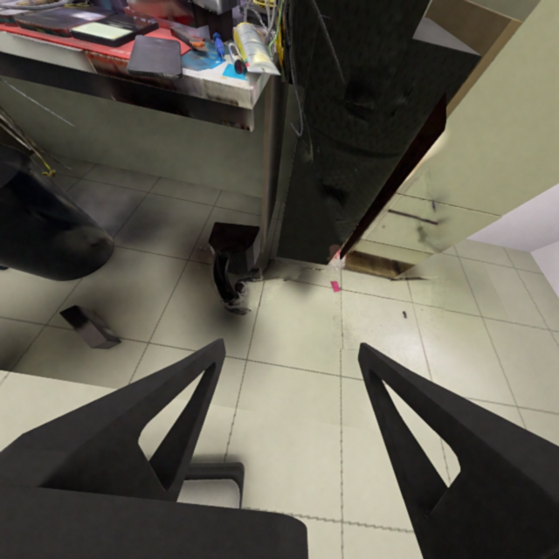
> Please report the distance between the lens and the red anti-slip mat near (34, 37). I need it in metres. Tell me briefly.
0.260 m or so.
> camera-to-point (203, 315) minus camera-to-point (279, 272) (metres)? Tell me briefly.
My estimate is -0.159 m.
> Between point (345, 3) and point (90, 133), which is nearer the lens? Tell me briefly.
Point (345, 3) is in front.
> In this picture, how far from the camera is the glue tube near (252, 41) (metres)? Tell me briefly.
0.279 m, roughly.
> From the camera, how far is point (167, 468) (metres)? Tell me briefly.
Roughly 0.070 m.
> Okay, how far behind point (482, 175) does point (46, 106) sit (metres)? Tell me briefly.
Roughly 0.441 m.
